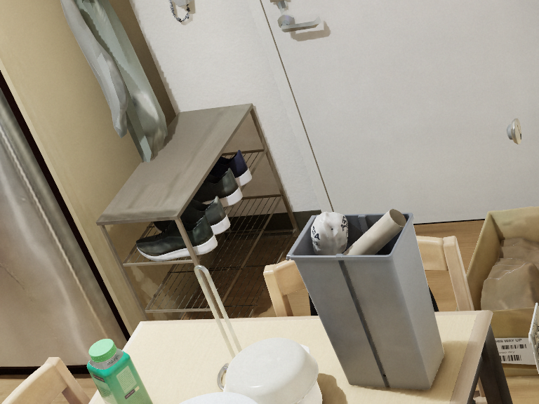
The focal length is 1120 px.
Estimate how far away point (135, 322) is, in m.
3.94
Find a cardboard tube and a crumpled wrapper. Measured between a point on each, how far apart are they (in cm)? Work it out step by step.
Cardboard tube: at (371, 239), depth ≈ 218.7 cm
Crumpled wrapper: at (325, 232), depth ≈ 221.8 cm
Offset in the image plane ≈ 8.8 cm
Depth offset = 221.8 - 218.7 = 3.1 cm
Straight-line distance = √(offset in the image plane² + depth offset²) = √(8.8² + 3.1²) = 9.3 cm
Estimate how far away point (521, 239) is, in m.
3.67
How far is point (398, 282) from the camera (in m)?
2.13
